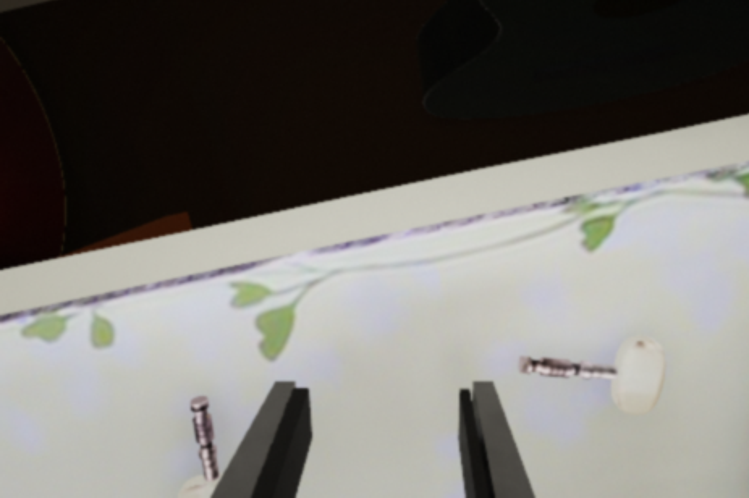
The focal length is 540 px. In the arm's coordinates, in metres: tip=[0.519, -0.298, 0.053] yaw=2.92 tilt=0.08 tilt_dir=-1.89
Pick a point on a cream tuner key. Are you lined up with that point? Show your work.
Cream tuner key: pixel (634, 385)
Spot straight below the gripper: (392, 324)
Offset right in the picture ≈ 0.070 m
Offset up in the picture ≈ -0.016 m
Picture right, in the arm's axes = (cos(yaw), sin(yaw)) = (cos(2.92), sin(2.92)) = (-0.976, 0.220)
Picture up, in the arm's axes = (-sin(yaw), cos(yaw)) = (-0.220, -0.976)
Move = offset right × picture right + offset up × picture up = 0.070 × (-0.976, 0.220) + (-0.016) × (-0.220, -0.976) = (-0.065, 0.031) m
Target = tip + move = (0.519, -0.298) + (-0.065, 0.031) = (0.454, -0.267) m
Distance to move = √((-0.065)² + 0.031²) = 0.072 m
Lined up (within 0.02 m)? 0.072 ≥ 0.02, so no
